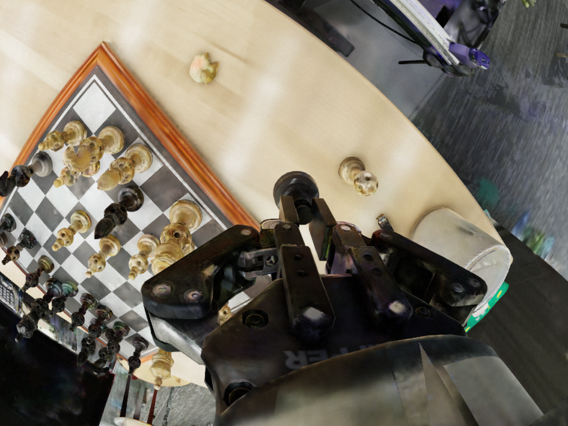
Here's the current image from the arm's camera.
Determine the displacement, expressed in the gripper frame, that brings the fingertips to the tan pawn at (138, 265). Answer in millimeters. Count right and up and forward as positive. [-151, -96, 69]
Measure how far the tall queen at (181, 217) is from the gripper's fingertips. Answer in millimeters. 154
Is the pawn at (67, 286) left or right of the gripper, and by how much in millimeters? Use signs: + is right. -307
For the hand to aim right at the pawn at (67, 286), up or down according to its camera? down
How far ahead, along the approach direction, is the pawn at (67, 286) from the gripper fingers in millimeters? 106
